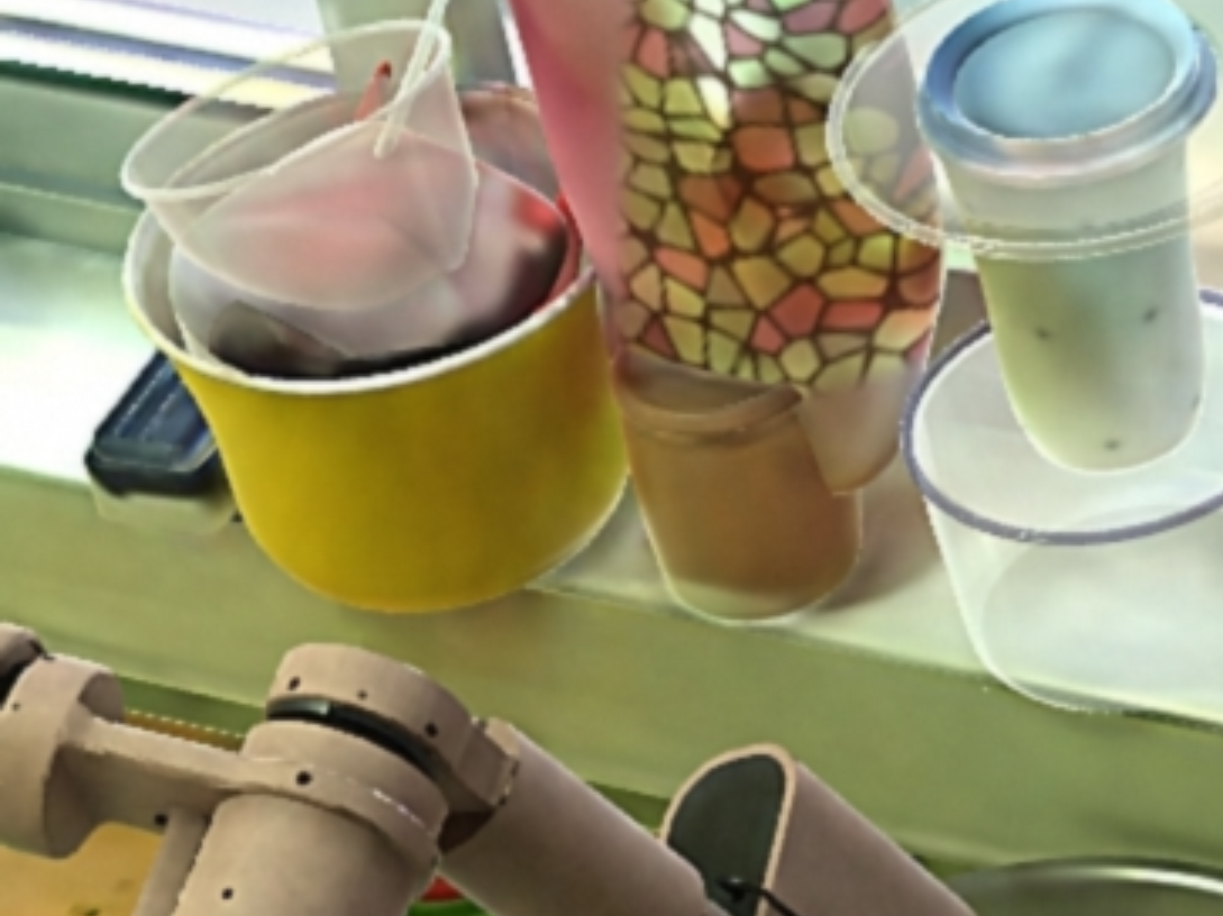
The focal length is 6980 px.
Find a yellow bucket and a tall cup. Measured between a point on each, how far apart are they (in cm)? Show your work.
Yellow bucket: pixel (405, 365), depth ≈ 235.4 cm
Tall cup: pixel (1089, 257), depth ≈ 223.7 cm
Offset in the image plane ≈ 23.5 cm
Depth offset = 235.4 − 223.7 = 11.7 cm
Total distance = √(offset in the image plane² + depth offset²) = √(23.5² + 11.7²) = 26.3 cm
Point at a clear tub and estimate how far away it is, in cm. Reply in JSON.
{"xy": [1150, 550], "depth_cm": 228.8}
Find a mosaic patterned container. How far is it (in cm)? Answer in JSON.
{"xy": [655, 58], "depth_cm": 228.5}
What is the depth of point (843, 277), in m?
2.33
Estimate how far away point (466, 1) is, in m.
2.44
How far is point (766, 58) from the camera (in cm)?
226.3
